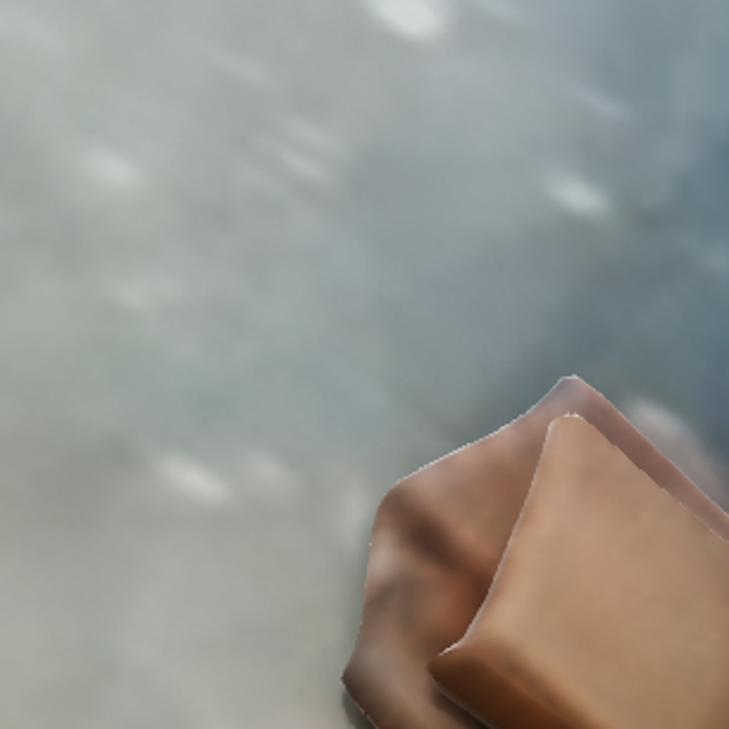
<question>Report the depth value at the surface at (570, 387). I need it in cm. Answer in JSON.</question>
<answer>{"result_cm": 34.1}</answer>
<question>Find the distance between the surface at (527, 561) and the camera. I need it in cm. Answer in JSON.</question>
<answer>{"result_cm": 31.6}</answer>
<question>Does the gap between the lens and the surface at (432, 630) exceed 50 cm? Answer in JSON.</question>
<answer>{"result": false}</answer>
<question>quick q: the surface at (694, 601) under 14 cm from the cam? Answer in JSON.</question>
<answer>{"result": false}</answer>
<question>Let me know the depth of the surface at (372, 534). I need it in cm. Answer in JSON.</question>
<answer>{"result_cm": 32.5}</answer>
